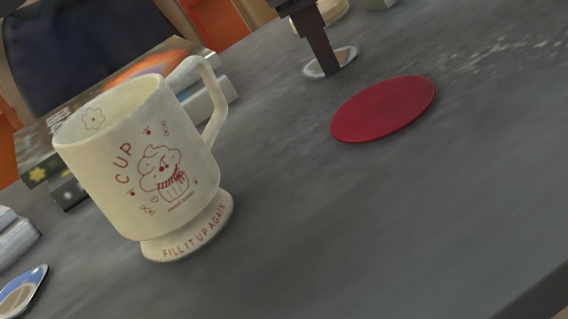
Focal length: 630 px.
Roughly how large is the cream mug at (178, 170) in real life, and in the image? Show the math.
True size ~ 13.3 cm
Edge pixels: (116, 85), (222, 229)
Apparent size = sqrt((222 - 116)**2 + (229 - 85)**2) = 179 px
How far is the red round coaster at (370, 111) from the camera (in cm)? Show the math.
True size ~ 8.6 cm
Edge pixels: (331, 135), (434, 84)
Apparent size = sqrt((434 - 331)**2 + (135 - 84)**2) = 115 px
Depth = focal length * true size / apparent size = 630 * 8.6 / 115 = 47.1 cm
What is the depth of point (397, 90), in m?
0.494
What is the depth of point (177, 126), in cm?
42.1
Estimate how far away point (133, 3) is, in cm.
122.8
